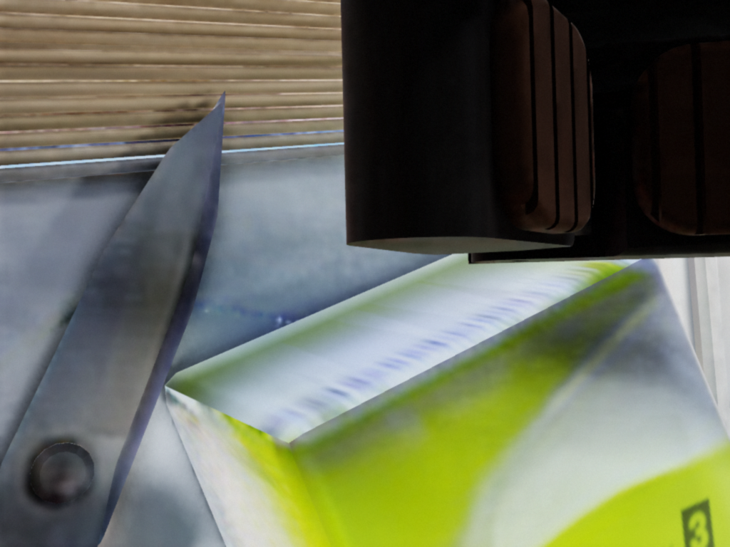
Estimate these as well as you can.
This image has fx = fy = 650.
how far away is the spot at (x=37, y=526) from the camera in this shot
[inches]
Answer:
Approx. 4.8 in
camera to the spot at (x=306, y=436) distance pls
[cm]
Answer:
Approx. 10.2 cm
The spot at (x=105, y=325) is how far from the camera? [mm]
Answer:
Approx. 132 mm
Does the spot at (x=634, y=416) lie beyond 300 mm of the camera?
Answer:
No
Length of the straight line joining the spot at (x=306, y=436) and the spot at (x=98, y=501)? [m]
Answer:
Approx. 0.052 m
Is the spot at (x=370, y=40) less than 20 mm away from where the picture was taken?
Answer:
No
